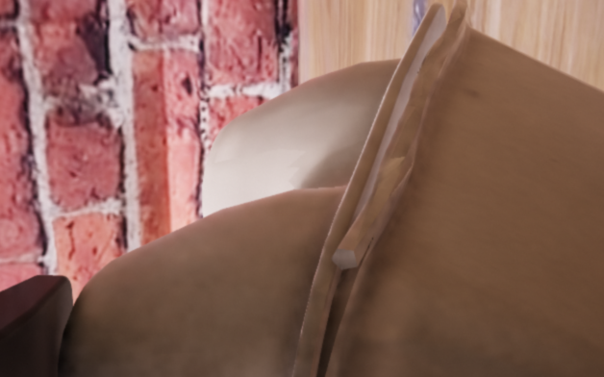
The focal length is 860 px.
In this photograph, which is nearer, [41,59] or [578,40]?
[578,40]

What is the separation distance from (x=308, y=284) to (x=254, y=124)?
2.24 inches

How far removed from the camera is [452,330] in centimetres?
7.7

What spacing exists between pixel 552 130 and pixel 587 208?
19mm

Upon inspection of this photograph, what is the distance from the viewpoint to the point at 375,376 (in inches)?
2.93

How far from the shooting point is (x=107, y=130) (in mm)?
716

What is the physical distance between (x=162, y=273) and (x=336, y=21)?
51.8 centimetres

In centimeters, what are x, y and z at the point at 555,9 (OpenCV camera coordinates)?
(9.4, -6.7, 31.8)

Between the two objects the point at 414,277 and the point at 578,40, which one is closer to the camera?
the point at 414,277

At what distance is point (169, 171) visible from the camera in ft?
2.460

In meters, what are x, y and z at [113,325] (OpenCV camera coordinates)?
(-0.021, 0.015, 0.095)

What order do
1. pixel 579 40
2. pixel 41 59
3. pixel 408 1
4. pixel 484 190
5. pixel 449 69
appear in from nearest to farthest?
pixel 484 190 < pixel 449 69 < pixel 579 40 < pixel 408 1 < pixel 41 59

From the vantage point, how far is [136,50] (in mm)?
708

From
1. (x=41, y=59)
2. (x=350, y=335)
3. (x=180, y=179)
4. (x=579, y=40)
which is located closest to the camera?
(x=350, y=335)

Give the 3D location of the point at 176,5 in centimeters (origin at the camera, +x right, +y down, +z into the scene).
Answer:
(-10.3, -15.0, 70.2)

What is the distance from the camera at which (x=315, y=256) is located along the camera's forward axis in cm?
8.6

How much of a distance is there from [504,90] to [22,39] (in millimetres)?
616

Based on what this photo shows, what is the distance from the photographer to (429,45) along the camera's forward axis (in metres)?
0.130

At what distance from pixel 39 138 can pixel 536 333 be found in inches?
26.21

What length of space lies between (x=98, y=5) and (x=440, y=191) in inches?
25.12

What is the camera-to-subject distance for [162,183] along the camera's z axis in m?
0.752

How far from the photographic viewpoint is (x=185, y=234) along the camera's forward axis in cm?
10.0

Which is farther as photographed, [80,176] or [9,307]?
[80,176]
